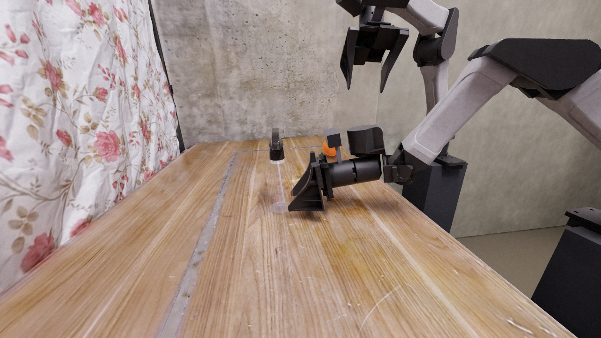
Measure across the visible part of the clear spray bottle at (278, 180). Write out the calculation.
Physical span ~ 12.0 cm
Opposite edges: (277, 160), (280, 213)
Span in pixels = sqrt((280 - 277)**2 + (213 - 160)**2) = 53 px
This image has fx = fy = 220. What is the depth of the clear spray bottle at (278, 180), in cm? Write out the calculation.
Distance = focal length * physical span / span in pixels = 220 * 12.0 / 53 = 49.8 cm
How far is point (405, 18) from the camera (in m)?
0.577
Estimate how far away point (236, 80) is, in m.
1.098
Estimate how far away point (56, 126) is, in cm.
42.0
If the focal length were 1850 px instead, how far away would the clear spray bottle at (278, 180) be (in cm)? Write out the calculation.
Distance = focal length * physical span / span in pixels = 1850 * 12.0 / 53 = 418.9 cm
